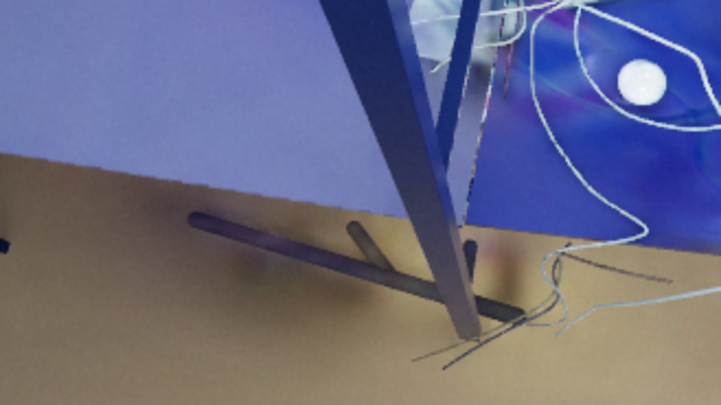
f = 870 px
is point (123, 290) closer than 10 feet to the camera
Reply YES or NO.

YES

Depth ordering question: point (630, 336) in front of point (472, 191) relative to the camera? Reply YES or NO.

NO

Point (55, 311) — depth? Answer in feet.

6.6 feet

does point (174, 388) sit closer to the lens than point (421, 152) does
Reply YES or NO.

NO

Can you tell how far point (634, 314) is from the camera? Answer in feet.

5.9 feet

